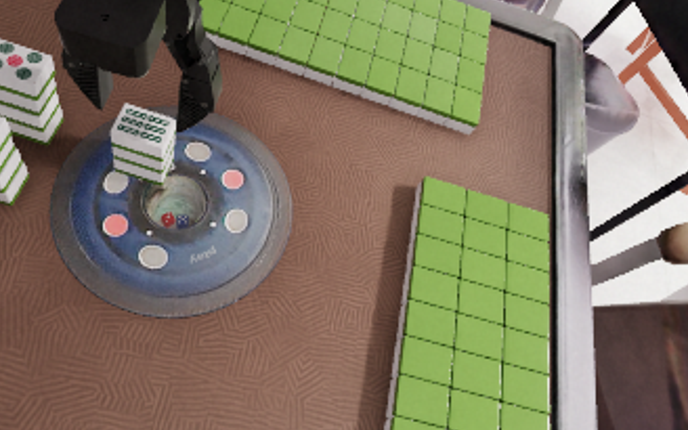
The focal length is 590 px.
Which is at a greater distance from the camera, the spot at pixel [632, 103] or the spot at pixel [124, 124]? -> The spot at pixel [632, 103].
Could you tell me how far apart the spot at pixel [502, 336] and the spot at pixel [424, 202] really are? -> 15.6 centimetres.
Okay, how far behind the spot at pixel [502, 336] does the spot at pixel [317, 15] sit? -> 12.0 centimetres.
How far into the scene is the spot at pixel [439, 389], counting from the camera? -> 55.6 centimetres.
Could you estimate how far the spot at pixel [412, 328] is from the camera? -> 57.4 centimetres.
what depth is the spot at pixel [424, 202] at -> 64.1 centimetres.
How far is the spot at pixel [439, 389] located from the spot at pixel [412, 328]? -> 5.9 centimetres.
